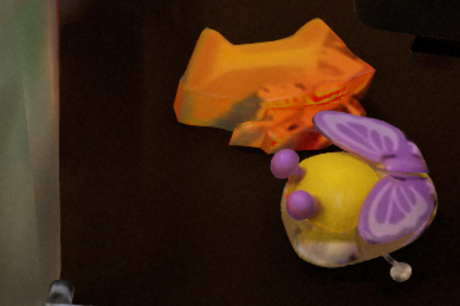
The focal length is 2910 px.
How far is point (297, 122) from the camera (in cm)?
109.1
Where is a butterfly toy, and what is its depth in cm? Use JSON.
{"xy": [350, 219], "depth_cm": 102.1}
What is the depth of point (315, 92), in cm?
108.8
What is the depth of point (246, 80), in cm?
110.2
